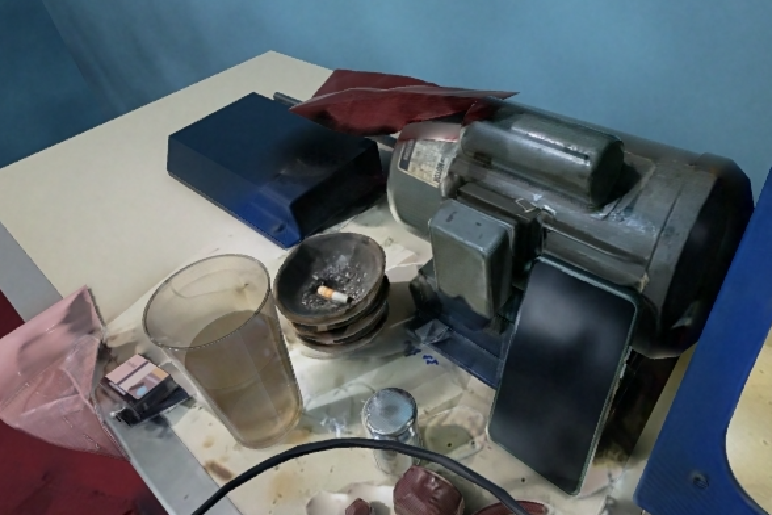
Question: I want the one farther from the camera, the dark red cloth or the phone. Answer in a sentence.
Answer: Comparing how far the dark red cloth and the phone are from the camera, the farther is the dark red cloth.

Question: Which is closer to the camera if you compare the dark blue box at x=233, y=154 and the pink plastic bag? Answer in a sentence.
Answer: Depth-wise, of the dark blue box at x=233, y=154 and the pink plastic bag, the nearer is the pink plastic bag.

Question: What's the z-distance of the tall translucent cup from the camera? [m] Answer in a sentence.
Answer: The z-distance from the camera to the tall translucent cup is 0.412 meters.

